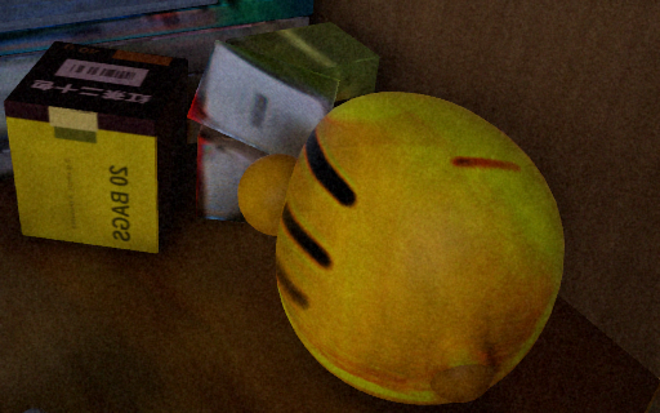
Operator: Determine the distance from the spot at pixel [471, 261] to the spot at pixel [451, 287].
[1] 8.5 centimeters [2] 2.4 centimeters [3] 1.3 centimeters [4] 4.5 centimeters
Robot: [3]
Operator: Relative to the spot at pixel [471, 261], how far back does the spot at pixel [61, 172] sit?
[1] 48.6 centimeters [2] 6.4 centimeters [3] 12.6 centimeters [4] 24.8 centimeters
Robot: [3]
Operator: What's the range from the camera to the spot at pixel [451, 287]?
[1] 156.7 centimeters [2] 71.5 centimeters [3] 32.6 centimeters [4] 343.7 centimeters
Robot: [3]
Operator: What's the distance to the spot at pixel [578, 309] from the camera position?
[1] 47.7 centimeters [2] 31.9 centimeters
Robot: [1]
Operator: For this image, determine the depth of the spot at pixel [593, 88].
[1] 82.6 centimeters [2] 22.2 centimeters [3] 42.8 centimeters [4] 159.3 centimeters
Robot: [3]
Operator: Is the separation between the spot at pixel [629, 26] and the camera under 20 centimeters?
[1] No [2] Yes
Robot: [1]
